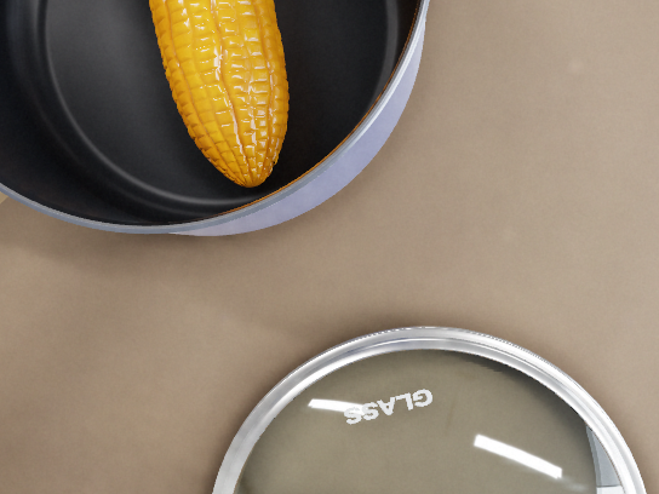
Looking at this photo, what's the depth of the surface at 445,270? 29.3 cm
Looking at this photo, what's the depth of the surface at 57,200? 24.6 cm
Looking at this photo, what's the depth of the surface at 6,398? 31.4 cm
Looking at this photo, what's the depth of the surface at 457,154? 29.5 cm
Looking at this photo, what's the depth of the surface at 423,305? 29.4 cm
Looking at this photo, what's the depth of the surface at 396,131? 29.8 cm
